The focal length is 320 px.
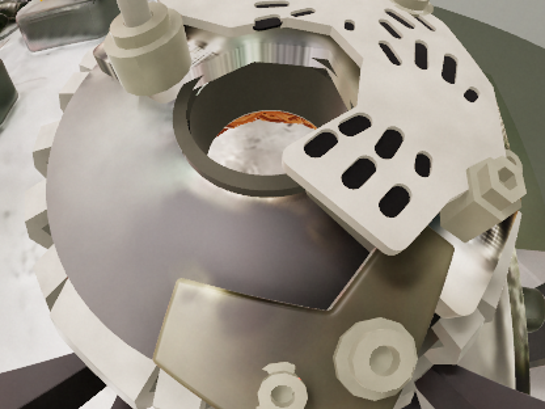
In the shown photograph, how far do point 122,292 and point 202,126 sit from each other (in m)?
0.044

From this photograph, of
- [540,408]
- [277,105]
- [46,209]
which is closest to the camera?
[540,408]

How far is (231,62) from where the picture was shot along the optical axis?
6.8 cm

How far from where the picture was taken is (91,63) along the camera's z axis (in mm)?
75

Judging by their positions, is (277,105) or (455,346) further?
(277,105)

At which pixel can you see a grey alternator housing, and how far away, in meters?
(244, 323), 0.043 meters

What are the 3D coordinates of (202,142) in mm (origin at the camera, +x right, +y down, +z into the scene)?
(-18, -16, 78)

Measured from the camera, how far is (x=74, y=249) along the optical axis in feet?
0.177

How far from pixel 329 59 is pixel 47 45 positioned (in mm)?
348

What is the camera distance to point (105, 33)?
0.264 meters

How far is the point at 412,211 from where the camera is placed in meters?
0.039

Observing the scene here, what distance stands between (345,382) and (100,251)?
47mm

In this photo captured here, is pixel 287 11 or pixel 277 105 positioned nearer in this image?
pixel 287 11

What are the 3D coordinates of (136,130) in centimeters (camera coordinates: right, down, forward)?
(-3.0, -1.6, 6.4)

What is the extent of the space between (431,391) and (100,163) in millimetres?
93

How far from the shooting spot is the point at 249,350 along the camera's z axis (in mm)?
41

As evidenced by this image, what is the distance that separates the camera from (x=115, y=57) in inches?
2.00

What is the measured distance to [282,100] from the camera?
3.39 inches
